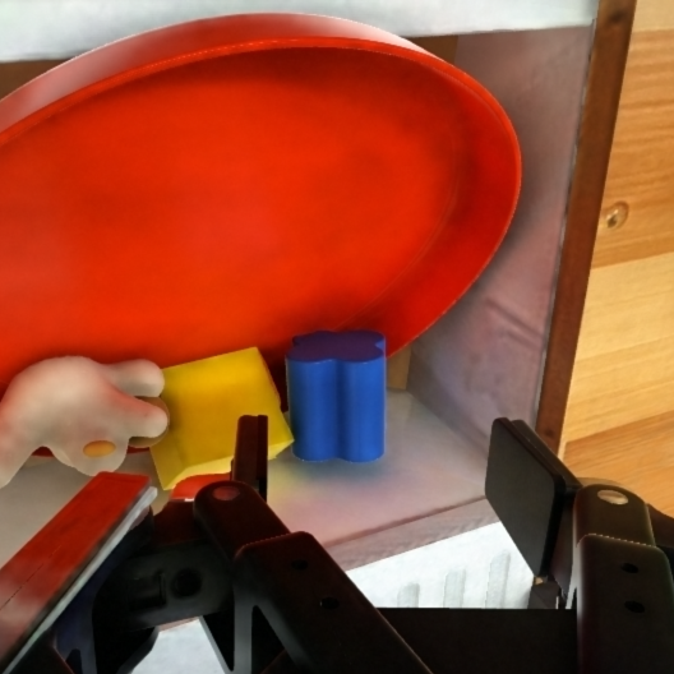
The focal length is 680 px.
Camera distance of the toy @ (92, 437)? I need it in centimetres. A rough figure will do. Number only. 21
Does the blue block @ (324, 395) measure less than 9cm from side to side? yes
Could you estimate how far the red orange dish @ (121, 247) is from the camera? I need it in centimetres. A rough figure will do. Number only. 19
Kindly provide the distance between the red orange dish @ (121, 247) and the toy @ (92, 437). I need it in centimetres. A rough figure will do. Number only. 6
